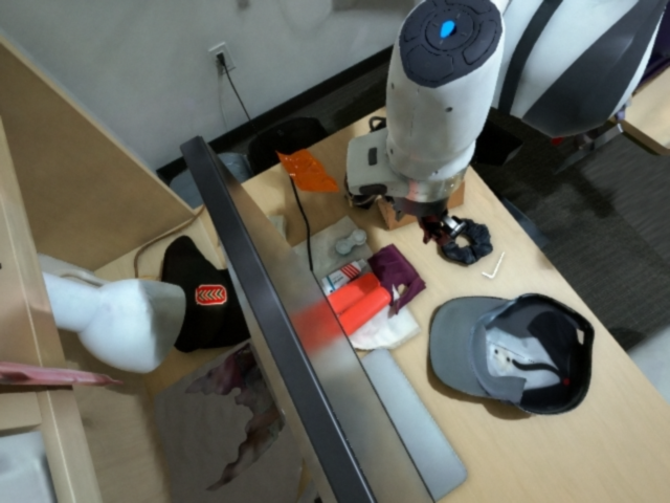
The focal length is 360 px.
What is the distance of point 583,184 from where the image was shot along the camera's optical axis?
1523 mm

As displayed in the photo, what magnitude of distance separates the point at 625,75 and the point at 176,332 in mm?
489

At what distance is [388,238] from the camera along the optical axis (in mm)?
727

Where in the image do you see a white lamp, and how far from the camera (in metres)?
[146, 319], 0.405 metres

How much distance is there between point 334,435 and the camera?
0.159 meters

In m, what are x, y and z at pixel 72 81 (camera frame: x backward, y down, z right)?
(-1.165, -0.552, -0.851)

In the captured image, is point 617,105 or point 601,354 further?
point 601,354

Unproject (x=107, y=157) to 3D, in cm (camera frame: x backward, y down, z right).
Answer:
(-54.2, -14.1, -34.4)

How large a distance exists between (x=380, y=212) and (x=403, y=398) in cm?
36.0

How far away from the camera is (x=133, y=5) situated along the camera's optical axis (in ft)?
3.533

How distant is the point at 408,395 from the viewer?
2.047 feet

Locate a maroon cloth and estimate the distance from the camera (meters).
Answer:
[387, 271], 0.700 meters

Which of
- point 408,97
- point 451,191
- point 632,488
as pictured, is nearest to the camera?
point 408,97

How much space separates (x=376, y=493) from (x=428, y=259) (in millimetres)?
580

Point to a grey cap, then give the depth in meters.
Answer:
(530, 341), 0.637 meters

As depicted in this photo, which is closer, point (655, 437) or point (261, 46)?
point (655, 437)

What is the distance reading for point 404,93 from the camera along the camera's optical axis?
26.5 centimetres

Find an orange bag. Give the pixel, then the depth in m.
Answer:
(305, 166), 0.736 m

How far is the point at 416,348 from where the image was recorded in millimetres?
655

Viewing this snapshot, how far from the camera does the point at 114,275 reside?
2.450 feet

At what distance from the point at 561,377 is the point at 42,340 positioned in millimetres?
703

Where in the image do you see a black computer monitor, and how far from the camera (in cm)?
(326, 392), 16.8 cm
